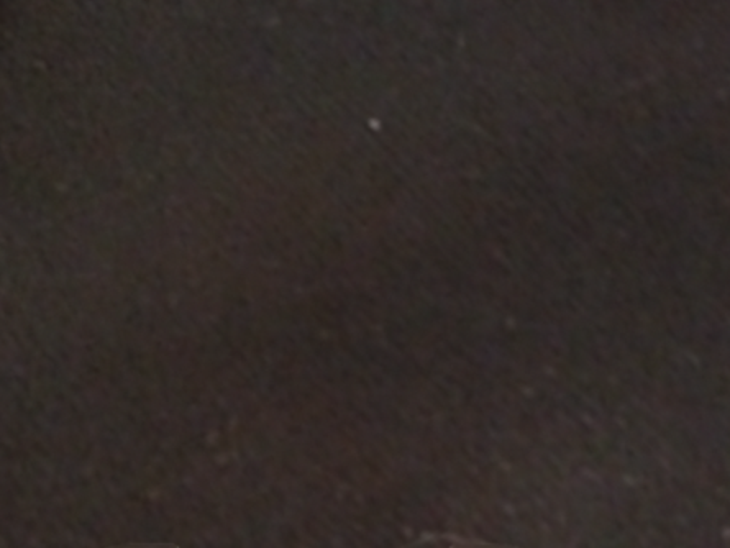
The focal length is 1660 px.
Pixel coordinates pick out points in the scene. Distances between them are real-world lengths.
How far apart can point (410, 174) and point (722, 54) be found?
0.167 ft

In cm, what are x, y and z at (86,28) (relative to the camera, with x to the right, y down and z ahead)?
(-4.2, -3.7, 25.2)

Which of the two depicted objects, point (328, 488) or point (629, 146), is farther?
point (629, 146)

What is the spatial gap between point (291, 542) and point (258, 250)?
0.043 metres

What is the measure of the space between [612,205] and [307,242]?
0.044 metres

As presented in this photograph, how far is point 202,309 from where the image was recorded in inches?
9.13

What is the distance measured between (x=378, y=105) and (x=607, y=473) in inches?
2.54

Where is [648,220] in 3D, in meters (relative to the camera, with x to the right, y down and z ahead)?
(0.040, -0.008, 0.237)

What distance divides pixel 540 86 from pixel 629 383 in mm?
48

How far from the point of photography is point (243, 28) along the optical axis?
25.2 centimetres

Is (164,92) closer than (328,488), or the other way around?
(328,488)

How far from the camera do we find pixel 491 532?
21.8 cm

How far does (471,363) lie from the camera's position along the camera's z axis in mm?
228

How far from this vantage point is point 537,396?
226mm

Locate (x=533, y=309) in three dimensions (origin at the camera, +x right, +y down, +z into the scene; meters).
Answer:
(0.024, 0.005, 0.232)

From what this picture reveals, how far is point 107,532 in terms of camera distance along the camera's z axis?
21.8 cm

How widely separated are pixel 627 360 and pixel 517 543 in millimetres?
31

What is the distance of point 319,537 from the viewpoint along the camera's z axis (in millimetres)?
218

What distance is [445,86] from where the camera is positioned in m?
0.247

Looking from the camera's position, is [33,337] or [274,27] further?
[274,27]

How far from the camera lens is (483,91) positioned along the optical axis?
247 mm
